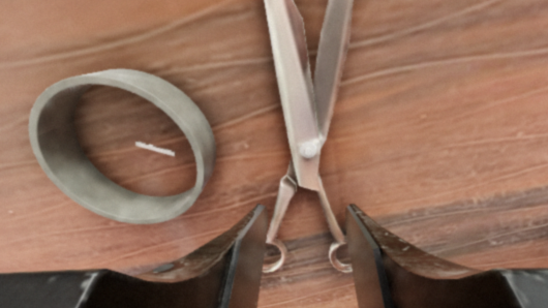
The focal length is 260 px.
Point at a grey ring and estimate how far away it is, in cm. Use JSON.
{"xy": [86, 188], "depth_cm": 12.6}
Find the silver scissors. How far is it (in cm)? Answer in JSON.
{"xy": [293, 82], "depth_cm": 11.3}
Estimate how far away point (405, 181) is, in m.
0.146
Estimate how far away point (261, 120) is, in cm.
12.7
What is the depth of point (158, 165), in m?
0.136
